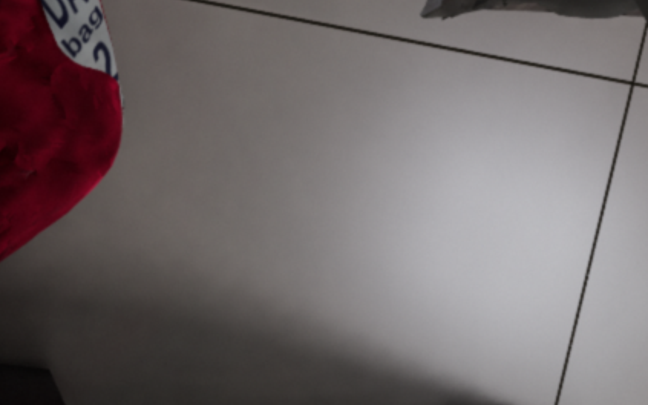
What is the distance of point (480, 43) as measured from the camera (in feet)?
4.523

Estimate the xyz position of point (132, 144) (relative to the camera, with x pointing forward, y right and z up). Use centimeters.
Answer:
(130.4, -15.8, 4.7)

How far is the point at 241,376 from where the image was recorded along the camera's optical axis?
137.3cm

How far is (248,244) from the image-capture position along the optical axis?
1352mm

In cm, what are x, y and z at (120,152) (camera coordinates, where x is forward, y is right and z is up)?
(130.2, -16.8, 4.1)

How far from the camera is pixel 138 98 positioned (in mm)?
1298

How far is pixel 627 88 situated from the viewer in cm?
142.9

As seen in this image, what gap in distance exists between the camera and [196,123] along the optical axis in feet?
4.321

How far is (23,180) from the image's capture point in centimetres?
118.7

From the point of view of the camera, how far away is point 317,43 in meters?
1.335

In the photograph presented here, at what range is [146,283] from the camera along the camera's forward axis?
1.331 meters
